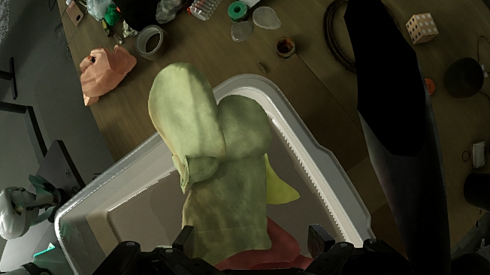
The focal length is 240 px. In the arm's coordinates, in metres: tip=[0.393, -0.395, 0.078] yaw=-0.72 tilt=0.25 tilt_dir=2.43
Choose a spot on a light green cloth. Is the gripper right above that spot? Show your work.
Light green cloth: at (182, 116)
Where the gripper would land: (259, 216)
Error right in the image ≈ -0.058 m
Error up in the image ≈ 0.092 m
Image right, in the arm's axes = (cos(yaw), sin(yaw)) = (cos(-0.72), sin(-0.72)) = (0.752, -0.659)
Image up, in the arm's axes = (-sin(yaw), cos(yaw)) = (0.659, 0.752)
Move = error right * image right + error up * image up = -0.058 * (0.752, -0.659) + 0.092 * (0.659, 0.752) = (0.017, 0.107) m
New position = tip + move = (0.393, -0.395) + (0.017, 0.107) = (0.410, -0.288) m
Length of the move = sqrt(0.017^2 + 0.107^2) = 0.108 m
Lined up (within 0.02 m)? 0.108 >= 0.02, so no
